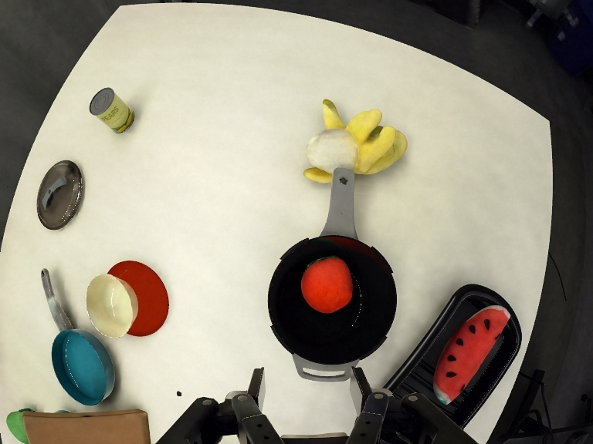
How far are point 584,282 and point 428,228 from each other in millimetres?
1804

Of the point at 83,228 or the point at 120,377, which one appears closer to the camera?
the point at 120,377

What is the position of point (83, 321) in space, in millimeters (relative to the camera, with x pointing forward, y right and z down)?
(305, -305, 143)

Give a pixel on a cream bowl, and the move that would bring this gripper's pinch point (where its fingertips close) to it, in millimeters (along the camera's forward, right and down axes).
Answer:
(116, 320), offset (121, -242, 19)

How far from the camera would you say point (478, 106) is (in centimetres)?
35.7

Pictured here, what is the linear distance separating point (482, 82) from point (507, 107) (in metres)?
0.06

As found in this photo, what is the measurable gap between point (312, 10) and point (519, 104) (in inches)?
54.79

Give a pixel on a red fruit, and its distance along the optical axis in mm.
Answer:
(333, 283), 260 mm

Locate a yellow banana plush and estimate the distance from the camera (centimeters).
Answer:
(341,140), 27.5 centimeters

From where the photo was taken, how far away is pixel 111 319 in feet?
0.97

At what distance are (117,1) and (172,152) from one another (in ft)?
3.97

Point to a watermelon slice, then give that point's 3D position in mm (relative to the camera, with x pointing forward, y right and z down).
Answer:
(452, 359), at (264, 180, 160)

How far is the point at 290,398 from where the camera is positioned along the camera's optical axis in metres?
0.30

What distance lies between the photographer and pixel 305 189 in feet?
1.10

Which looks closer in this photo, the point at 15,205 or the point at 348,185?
the point at 348,185

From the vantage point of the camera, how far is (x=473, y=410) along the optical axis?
259mm

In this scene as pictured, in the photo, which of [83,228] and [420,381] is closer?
[420,381]

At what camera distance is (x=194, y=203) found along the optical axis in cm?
33.1

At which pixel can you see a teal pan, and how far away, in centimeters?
(86, 365), 29.2 centimeters

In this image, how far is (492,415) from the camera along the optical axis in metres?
0.28

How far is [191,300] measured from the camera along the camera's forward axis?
0.31 metres

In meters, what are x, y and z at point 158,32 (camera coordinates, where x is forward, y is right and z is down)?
(0.377, -0.244, -0.336)

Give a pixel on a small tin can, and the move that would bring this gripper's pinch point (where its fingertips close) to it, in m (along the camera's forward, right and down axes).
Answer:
(120, 120), offset (0.145, -0.253, -0.251)
